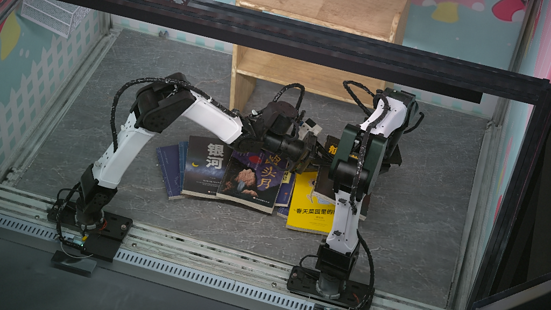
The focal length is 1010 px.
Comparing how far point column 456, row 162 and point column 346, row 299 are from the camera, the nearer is point column 346, row 299.
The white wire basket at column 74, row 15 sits two hundred forty-four centimetres from the camera.
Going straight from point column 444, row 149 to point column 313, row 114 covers thirty-seven centimetres.
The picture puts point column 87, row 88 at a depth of two hundred eighty-two centimetres.
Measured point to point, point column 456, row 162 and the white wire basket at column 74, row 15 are one hundred eight centimetres apart.
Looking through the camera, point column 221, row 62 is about two hundred ninety-five centimetres away.
